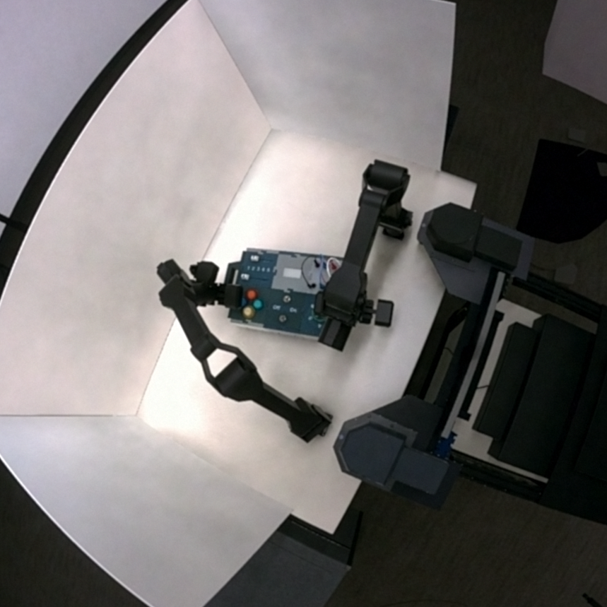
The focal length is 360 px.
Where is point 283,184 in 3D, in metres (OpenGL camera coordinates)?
(-0.067, 0.396, -1.148)

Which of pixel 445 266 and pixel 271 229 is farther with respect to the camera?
pixel 271 229

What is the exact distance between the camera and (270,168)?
3.856ft

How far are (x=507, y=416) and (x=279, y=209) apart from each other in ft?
3.01

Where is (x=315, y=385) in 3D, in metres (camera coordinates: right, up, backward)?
(0.033, -0.226, -0.976)

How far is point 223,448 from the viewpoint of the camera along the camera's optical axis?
990 mm

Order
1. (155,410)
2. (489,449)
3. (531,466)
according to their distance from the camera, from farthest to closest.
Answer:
(155,410)
(489,449)
(531,466)

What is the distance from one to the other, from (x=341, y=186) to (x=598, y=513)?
1.23m

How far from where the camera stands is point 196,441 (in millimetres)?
1013

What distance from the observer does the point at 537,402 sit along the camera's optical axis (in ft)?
2.57

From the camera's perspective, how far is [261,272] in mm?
995

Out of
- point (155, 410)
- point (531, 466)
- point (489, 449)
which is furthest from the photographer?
point (155, 410)

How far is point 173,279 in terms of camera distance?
75.7 centimetres

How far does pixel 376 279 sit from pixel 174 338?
65.7 centimetres

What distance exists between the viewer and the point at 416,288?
974 millimetres

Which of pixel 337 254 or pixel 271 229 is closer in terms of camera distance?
pixel 337 254

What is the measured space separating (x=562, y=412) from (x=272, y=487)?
83.6 centimetres

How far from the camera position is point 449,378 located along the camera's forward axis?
801 millimetres

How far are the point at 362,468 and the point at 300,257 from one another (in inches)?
22.21

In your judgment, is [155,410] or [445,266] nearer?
[445,266]

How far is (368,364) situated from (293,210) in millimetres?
529

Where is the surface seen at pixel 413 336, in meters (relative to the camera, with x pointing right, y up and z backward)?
(0.298, -0.087, -0.947)

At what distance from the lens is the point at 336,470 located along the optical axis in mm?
907
